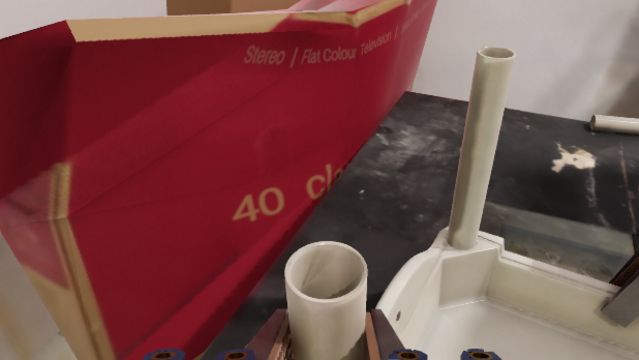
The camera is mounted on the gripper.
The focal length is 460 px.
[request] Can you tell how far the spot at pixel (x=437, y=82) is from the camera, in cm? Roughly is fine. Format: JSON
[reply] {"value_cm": 132}
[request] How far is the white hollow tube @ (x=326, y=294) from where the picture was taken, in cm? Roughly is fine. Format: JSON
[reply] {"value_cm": 17}
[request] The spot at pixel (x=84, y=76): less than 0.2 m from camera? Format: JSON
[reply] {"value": false}
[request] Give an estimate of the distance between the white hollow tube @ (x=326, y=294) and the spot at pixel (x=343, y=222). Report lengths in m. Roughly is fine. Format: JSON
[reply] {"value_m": 0.42}
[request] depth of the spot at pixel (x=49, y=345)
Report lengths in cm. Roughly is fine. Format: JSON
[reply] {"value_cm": 96}
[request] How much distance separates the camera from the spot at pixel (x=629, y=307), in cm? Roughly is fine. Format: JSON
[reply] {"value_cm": 36}
